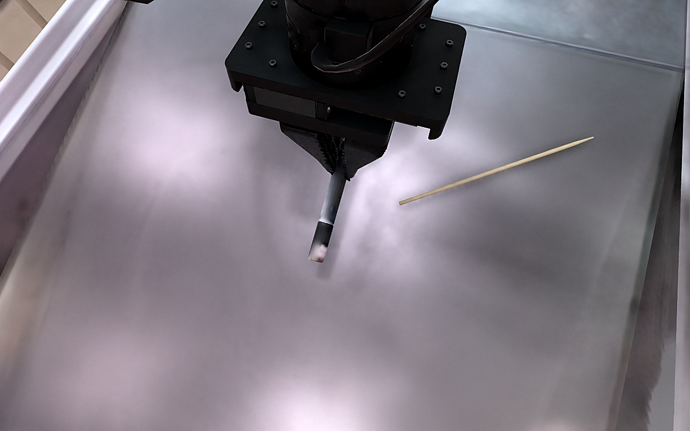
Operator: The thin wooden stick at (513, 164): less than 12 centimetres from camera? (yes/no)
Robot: No
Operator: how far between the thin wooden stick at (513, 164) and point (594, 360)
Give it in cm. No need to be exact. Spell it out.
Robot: Fourteen centimetres
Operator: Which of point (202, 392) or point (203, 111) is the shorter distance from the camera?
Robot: Point (202, 392)
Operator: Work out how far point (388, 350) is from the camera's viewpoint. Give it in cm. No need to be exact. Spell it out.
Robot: Twenty-seven centimetres
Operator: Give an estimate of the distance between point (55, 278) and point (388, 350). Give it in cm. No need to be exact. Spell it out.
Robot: Twenty-seven centimetres
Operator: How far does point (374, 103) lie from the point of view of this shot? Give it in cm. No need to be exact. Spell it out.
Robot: Seventeen centimetres
